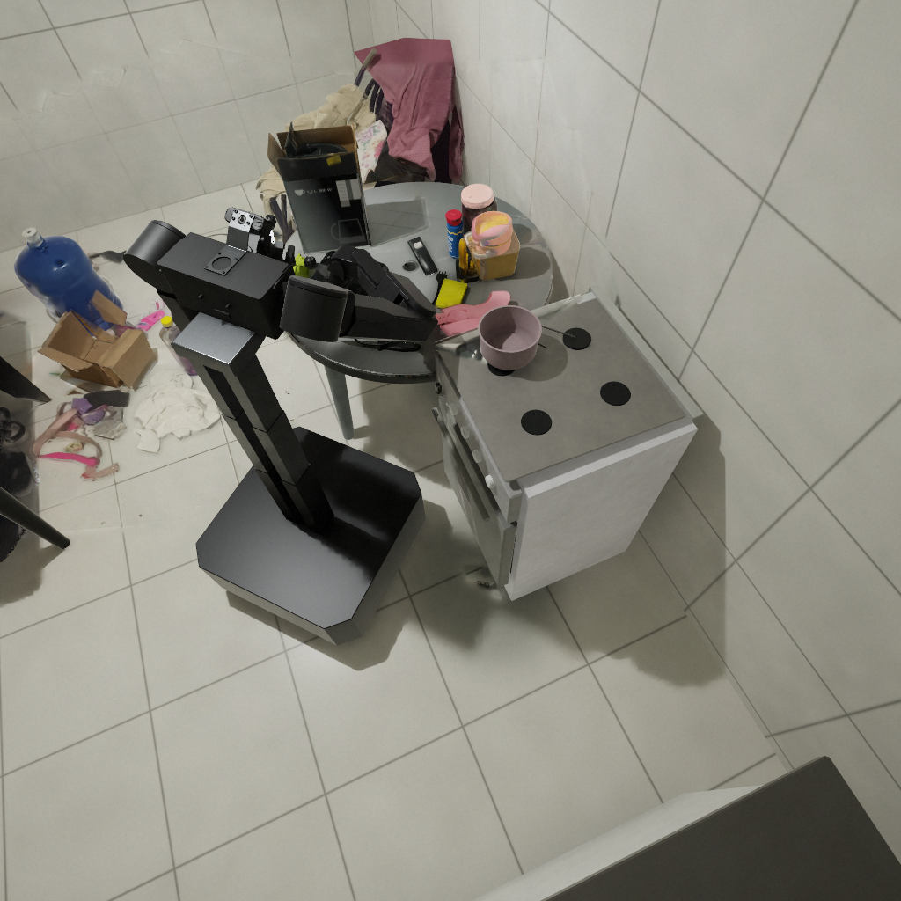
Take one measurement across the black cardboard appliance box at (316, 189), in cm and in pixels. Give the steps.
True size ≈ 23.4 cm
Edges: (286, 194), (362, 184)
Size in pixels = √((362 − 286)² + (194 − 184)²) = 77 px
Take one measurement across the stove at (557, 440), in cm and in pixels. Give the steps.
True size ≈ 55.4 cm
Edges: (479, 468), (688, 394)
Size in pixels = √((688 − 479)² + (468 − 394)²) = 222 px
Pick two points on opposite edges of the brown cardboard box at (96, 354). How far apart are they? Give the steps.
True size ≈ 25.7 cm
Edges: (88, 381), (104, 330)
Size in pixels = √((104 − 88)² + (381 − 330)²) = 53 px
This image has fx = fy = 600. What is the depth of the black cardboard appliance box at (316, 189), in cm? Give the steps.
Distance from the camera = focal length × true size ÷ size in pixels = 600 × 23.4 ÷ 77 = 182.3 cm
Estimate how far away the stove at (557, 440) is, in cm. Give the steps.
Distance from the camera = focal length × true size ÷ size in pixels = 600 × 55.4 ÷ 222 = 149.7 cm
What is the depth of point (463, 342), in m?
1.61
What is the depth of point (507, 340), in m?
1.58
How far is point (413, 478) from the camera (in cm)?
209.5
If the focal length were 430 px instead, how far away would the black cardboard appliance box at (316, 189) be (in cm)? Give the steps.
Distance from the camera = focal length × true size ÷ size in pixels = 430 × 23.4 ÷ 77 = 130.7 cm
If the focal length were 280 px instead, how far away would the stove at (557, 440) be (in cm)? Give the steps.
Distance from the camera = focal length × true size ÷ size in pixels = 280 × 55.4 ÷ 222 = 69.9 cm
